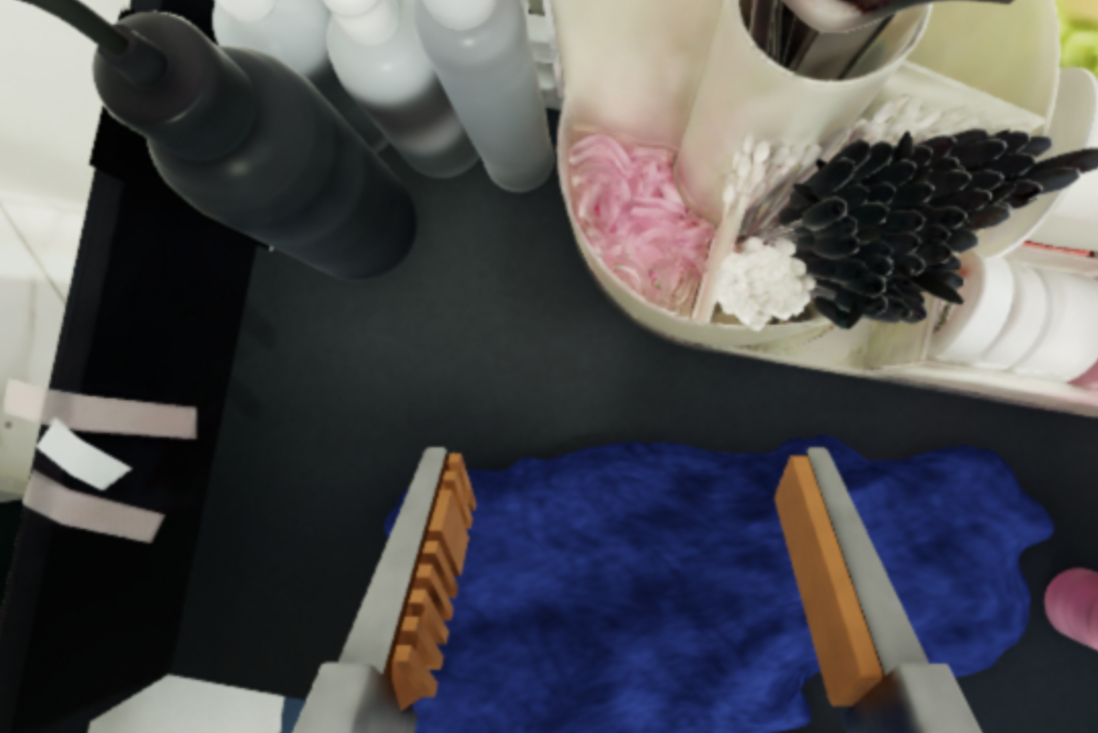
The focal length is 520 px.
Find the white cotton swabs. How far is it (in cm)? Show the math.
Location: (766, 276)
Opposite edges: (721, 306), (799, 261)
Size in pixels = sqrt((799 - 721)^2 + (306 - 261)^2) = 90 px
True size ≈ 2.6 cm
Depth = focal length * true size / size in pixels = 520 * 2.6 / 90 = 15.0 cm
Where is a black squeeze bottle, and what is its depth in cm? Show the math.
Location: (298, 199)
Opposite edges: (249, 236), (338, 114)
Size in pixels = sqrt((338 - 249)^2 + (236 - 114)^2) = 151 px
True size ≈ 5.3 cm
Depth = focal length * true size / size in pixels = 520 * 5.3 / 151 = 18.3 cm
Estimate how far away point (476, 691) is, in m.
0.22
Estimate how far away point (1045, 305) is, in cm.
19.1
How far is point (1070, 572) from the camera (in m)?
0.25
